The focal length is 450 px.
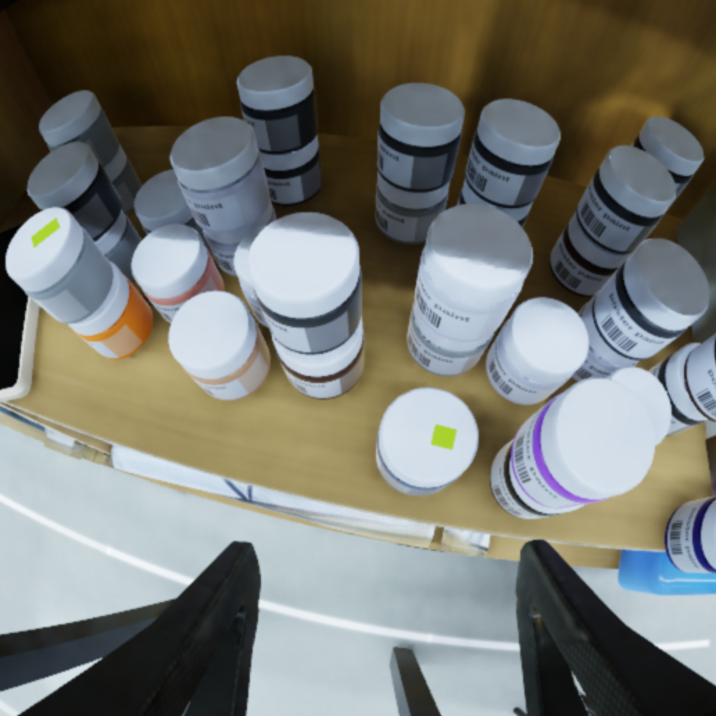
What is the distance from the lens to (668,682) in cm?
4.2

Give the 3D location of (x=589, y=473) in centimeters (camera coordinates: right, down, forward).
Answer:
(8.2, 4.1, 14.2)

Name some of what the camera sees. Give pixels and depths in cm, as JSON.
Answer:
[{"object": "paint jar", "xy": [305, 337], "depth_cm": 19.8}]

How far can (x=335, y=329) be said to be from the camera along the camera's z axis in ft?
0.651

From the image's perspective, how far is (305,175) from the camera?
0.974ft

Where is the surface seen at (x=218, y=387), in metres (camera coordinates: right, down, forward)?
(-0.076, 0.016, 0.240)

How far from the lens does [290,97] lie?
0.234m

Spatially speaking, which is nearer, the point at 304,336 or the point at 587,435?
the point at 587,435

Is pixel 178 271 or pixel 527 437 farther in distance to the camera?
pixel 178 271

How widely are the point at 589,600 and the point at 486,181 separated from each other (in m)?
0.229

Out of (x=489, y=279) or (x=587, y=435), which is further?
(x=489, y=279)

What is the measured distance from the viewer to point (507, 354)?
0.757 feet

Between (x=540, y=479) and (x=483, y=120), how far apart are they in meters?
0.185

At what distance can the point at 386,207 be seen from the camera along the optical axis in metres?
0.280

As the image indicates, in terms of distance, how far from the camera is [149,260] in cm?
24.4

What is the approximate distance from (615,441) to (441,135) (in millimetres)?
172

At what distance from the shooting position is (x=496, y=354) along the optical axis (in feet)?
0.807

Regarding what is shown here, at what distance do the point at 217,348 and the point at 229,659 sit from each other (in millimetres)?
163
